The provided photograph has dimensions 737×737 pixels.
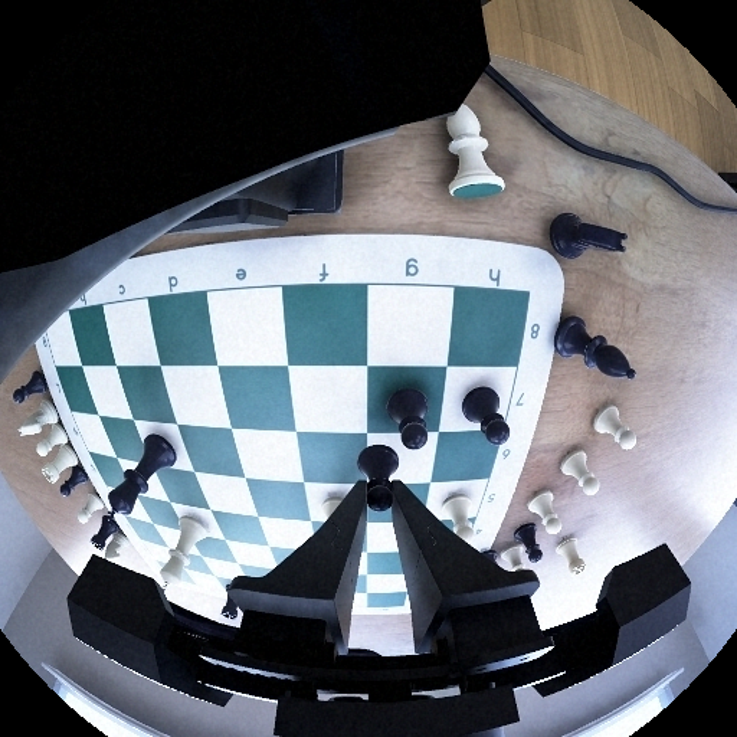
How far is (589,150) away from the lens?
0.098 m

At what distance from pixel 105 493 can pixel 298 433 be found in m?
0.220

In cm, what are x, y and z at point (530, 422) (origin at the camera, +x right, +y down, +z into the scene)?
(9.4, 3.1, 16.1)

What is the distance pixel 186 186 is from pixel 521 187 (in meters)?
0.140

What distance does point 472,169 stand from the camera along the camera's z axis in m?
0.097

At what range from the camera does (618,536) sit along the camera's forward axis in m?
0.233

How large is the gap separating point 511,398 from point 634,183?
14.7cm

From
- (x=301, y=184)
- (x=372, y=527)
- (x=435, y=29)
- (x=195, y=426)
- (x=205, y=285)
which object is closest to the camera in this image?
(x=435, y=29)

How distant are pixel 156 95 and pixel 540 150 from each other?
0.496 ft

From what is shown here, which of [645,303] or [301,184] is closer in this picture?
[301,184]

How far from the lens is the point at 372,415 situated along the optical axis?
15.8 centimetres

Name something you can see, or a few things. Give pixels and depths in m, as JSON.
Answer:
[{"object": "black cable", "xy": [659, 174], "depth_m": 0.096}, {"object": "black king", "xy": [128, 495], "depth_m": 0.123}, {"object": "dark blue knight", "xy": [570, 228], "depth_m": 0.109}, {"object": "white chess king", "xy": [169, 572], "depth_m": 0.150}]

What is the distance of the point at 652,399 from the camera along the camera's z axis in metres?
0.160

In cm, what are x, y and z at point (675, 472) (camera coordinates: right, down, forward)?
(32.3, 11.0, 19.9)

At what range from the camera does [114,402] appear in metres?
0.157

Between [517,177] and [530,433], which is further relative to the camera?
[530,433]

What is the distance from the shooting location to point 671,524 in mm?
247

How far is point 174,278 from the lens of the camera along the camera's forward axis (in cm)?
12.8
